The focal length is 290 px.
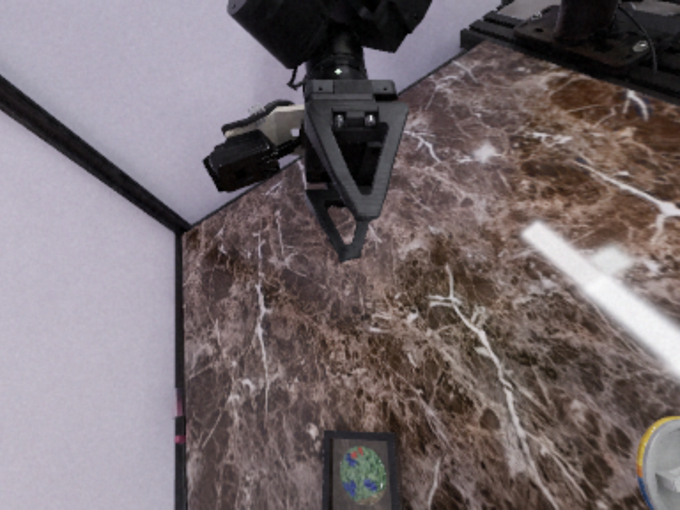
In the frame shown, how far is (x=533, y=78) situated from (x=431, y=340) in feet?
1.42

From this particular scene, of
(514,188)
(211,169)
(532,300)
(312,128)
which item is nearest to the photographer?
(312,128)

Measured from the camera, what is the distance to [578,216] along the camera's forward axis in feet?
1.08

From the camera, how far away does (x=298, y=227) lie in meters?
0.47

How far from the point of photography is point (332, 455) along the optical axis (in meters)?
0.28

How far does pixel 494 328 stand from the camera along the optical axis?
300 mm

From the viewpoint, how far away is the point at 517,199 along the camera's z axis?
1.195 ft

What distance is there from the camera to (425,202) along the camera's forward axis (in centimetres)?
40.9

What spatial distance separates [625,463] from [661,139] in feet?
1.10

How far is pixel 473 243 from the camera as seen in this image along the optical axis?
1.162 ft

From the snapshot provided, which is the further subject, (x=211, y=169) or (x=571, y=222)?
(x=571, y=222)

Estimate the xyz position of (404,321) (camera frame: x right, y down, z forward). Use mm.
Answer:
(71, 76, 334)

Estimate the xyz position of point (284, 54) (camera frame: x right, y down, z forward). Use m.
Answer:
(-0.048, -0.164, 0.229)

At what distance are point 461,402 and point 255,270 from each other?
331mm

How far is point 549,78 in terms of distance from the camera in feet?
1.46

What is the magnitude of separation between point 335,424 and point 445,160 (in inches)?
15.01

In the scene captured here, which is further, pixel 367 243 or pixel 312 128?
pixel 367 243
